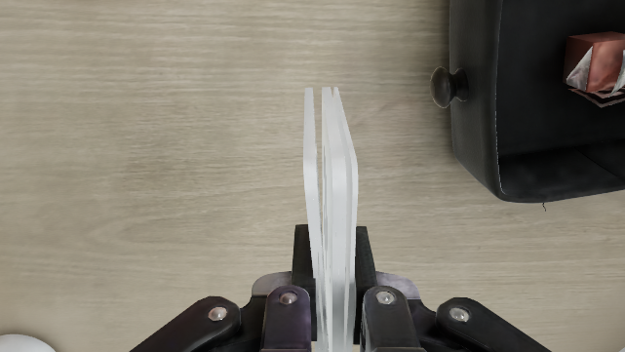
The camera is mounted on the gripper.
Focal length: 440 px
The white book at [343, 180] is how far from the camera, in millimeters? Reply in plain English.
From the viewpoint of this photo, the white book at [343, 180] is 118 mm away.
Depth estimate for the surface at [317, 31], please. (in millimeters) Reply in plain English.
The z-distance from the camera to the surface at [317, 31] is 277 mm.
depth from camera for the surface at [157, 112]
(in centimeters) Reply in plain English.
The surface at [157, 112] has a depth from the camera of 29.5 cm.
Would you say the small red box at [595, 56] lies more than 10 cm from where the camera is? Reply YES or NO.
YES
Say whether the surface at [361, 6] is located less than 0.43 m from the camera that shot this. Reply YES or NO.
YES
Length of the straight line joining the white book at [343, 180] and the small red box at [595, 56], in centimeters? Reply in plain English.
From the white book at [343, 180] to the small red box at [595, 56] it is 21.6 cm.
